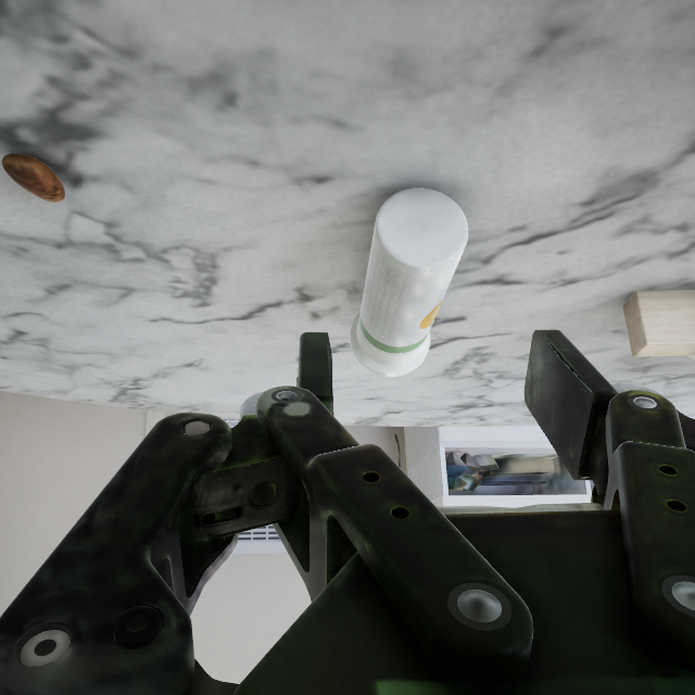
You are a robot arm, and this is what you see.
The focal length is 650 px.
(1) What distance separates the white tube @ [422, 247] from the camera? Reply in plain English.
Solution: From the viewpoint of this photo, the white tube @ [422, 247] is 19.4 centimeters away.
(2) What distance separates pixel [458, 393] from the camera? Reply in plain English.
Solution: From the viewpoint of this photo, pixel [458, 393] is 42.1 centimeters away.
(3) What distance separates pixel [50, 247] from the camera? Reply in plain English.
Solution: From the viewpoint of this photo, pixel [50, 247] is 23.1 centimeters away.
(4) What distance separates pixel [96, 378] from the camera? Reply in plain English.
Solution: From the viewpoint of this photo, pixel [96, 378] is 37.0 centimeters away.
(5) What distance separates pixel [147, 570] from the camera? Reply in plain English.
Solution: From the viewpoint of this photo, pixel [147, 570] is 8.3 centimeters away.
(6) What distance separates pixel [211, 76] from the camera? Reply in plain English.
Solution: From the viewpoint of this photo, pixel [211, 76] is 15.7 centimeters away.
